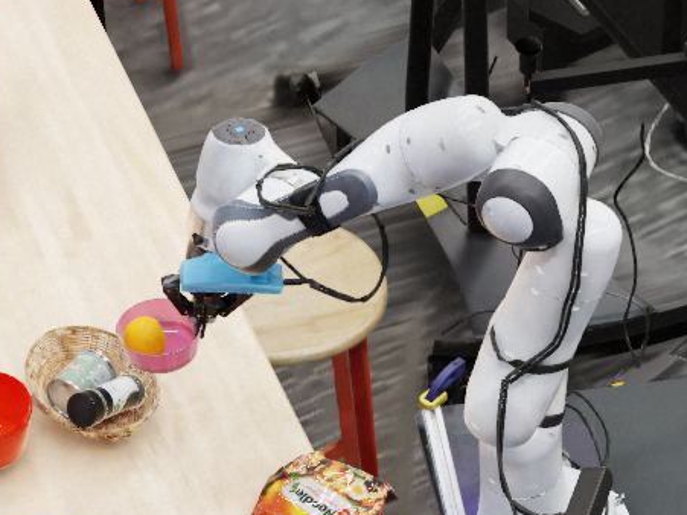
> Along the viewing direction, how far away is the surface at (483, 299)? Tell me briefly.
The surface at (483, 299) sits about 5.90 m away.
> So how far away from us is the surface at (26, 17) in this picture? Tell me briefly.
Roughly 5.26 m from the viewpoint.
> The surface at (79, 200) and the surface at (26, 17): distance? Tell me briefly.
The distance is about 0.46 m.
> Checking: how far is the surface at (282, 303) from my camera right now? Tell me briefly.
5.20 m, roughly.
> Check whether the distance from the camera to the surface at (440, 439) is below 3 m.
No
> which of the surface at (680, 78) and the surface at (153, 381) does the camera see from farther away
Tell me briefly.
The surface at (680, 78) is farther.
